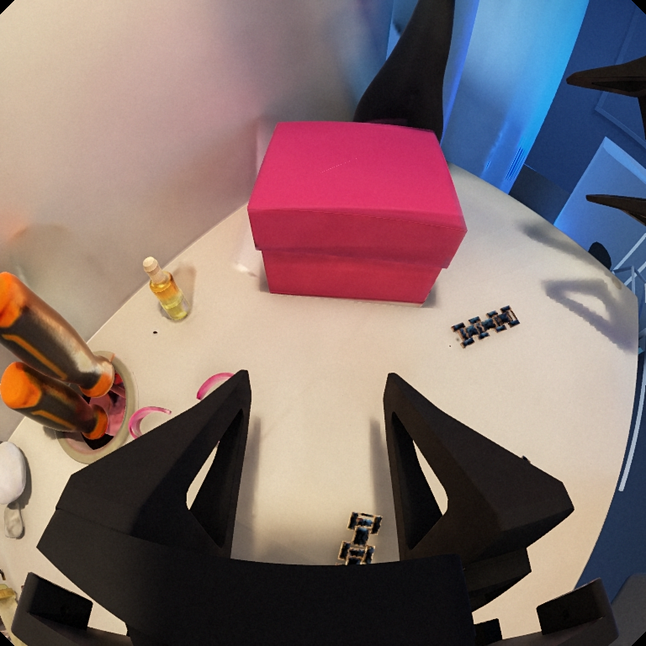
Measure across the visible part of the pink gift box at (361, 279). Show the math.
Actual size ≈ 9.9 cm
Opposite edges: (265, 270), (432, 287)
Apparent size = √((432 − 265)² + (287 − 270)²) = 168 px
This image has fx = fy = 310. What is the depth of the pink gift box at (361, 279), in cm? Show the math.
Depth = focal length × actual size ÷ apparent size = 310 × 9.9 ÷ 168 = 18.3 cm
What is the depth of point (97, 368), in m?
0.142
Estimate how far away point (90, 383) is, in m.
0.139
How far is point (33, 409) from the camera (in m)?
0.104
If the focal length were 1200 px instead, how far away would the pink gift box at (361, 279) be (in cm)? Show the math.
Depth = focal length × actual size ÷ apparent size = 1200 × 9.9 ÷ 168 = 70.7 cm
